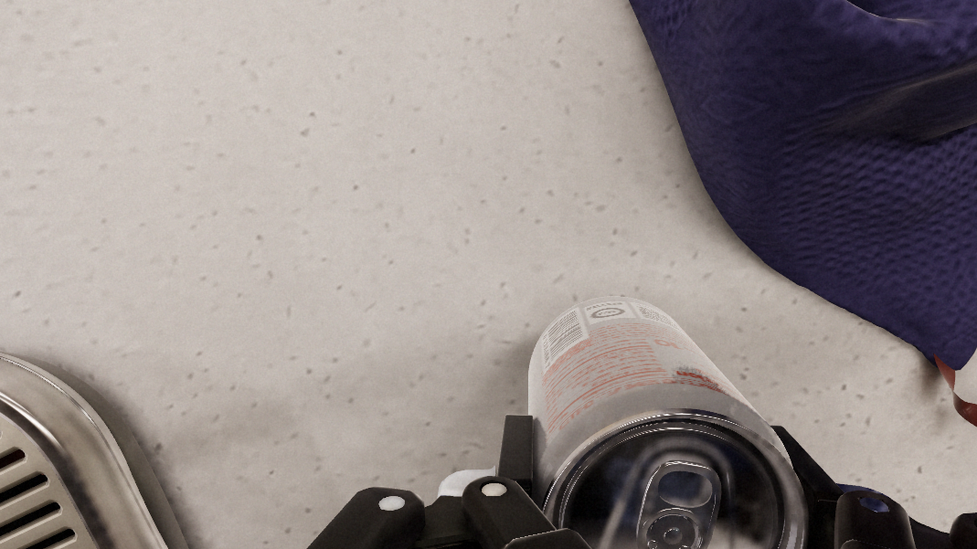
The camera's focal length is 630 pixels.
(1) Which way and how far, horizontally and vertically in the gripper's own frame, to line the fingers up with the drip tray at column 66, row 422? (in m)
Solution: left by 0.193, down by 0.015
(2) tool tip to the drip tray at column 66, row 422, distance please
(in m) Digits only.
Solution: 0.200
